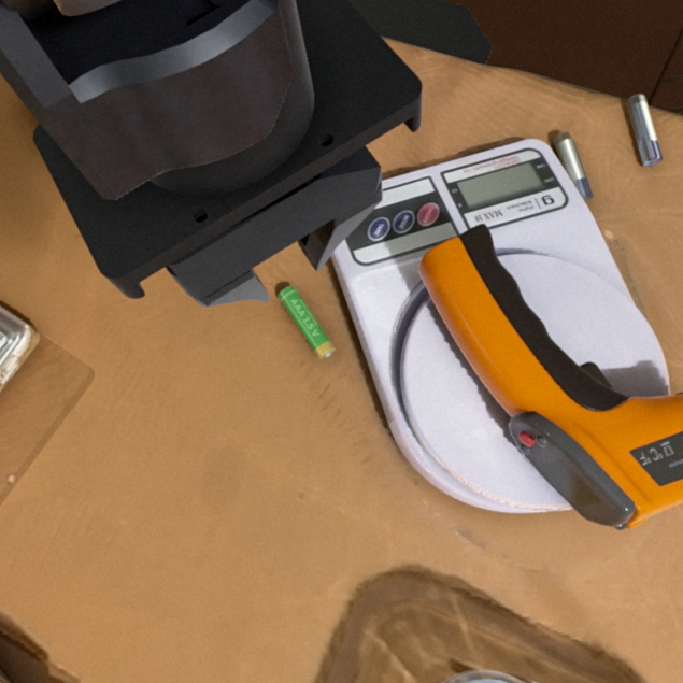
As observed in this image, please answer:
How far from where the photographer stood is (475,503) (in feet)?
0.941

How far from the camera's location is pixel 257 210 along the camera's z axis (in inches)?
6.35

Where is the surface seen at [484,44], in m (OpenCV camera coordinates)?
(0.232, -0.487, 0.998)

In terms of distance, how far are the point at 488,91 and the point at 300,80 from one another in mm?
261

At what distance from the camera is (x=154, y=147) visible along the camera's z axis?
12.9 centimetres

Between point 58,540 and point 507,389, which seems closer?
point 507,389

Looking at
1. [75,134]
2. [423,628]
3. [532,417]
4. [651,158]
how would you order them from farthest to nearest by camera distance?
[651,158] > [423,628] > [532,417] > [75,134]

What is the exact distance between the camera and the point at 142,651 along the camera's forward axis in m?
0.274

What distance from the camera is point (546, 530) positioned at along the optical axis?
0.985ft

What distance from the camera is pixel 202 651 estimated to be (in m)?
0.275

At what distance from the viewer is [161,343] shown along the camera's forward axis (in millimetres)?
319

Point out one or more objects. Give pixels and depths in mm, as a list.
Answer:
- orange infrared thermometer (660, 453): 240 mm
- green battery (295, 301): 318 mm

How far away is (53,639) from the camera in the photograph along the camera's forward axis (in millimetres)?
273

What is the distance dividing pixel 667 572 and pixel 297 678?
191mm

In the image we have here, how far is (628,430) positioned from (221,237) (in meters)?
0.183

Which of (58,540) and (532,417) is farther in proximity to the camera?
(58,540)

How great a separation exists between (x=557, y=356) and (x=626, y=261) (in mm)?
123

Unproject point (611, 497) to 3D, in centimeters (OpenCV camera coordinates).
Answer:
(10.5, 6.2, 23.2)
